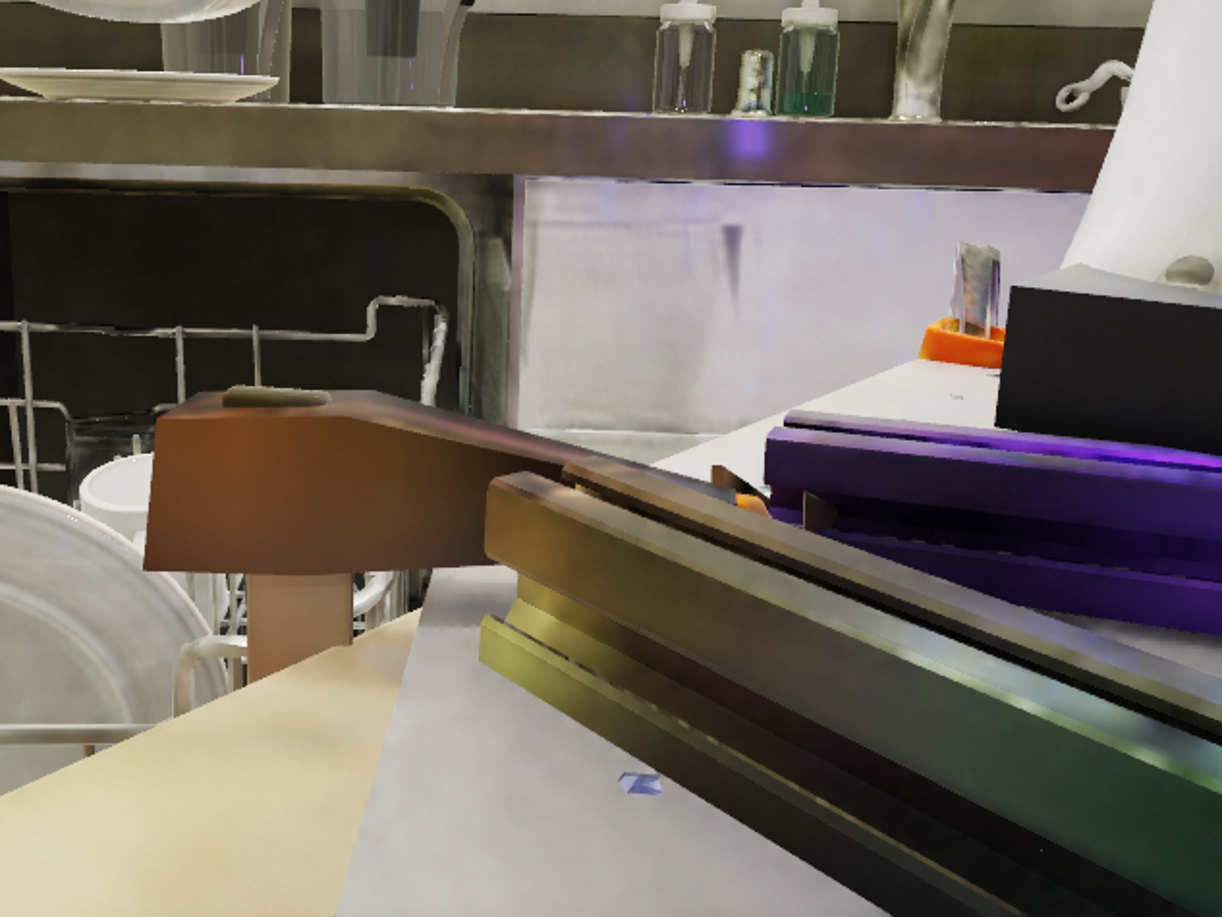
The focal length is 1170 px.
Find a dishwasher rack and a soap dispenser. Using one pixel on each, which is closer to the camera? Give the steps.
Dishwasher rack: at (101, 435), depth ≈ 88.4 cm
Soap dispenser: at (807, 91), depth ≈ 127.0 cm
Depths: 88.4 < 127.0
Closer to the camera: dishwasher rack
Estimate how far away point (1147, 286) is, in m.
0.217
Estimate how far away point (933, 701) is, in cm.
11.4
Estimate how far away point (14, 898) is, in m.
0.135
